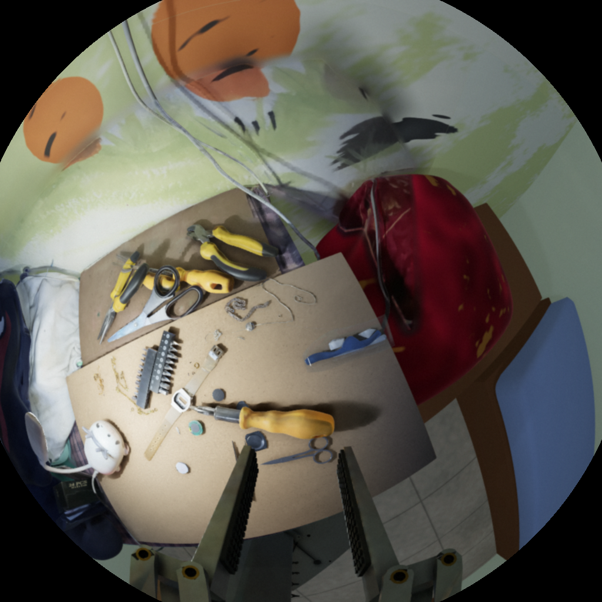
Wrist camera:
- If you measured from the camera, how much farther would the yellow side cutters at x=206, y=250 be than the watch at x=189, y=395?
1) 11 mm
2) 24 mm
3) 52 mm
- 3) 52 mm
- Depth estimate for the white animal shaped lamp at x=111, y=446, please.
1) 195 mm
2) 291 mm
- 1) 195 mm
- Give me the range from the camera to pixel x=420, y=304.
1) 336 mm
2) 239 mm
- 1) 336 mm
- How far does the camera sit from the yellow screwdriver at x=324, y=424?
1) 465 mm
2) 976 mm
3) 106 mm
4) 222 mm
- 4) 222 mm
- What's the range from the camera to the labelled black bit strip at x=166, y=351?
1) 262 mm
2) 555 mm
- 1) 262 mm
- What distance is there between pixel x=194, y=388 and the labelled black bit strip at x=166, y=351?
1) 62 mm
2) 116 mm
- 1) 62 mm
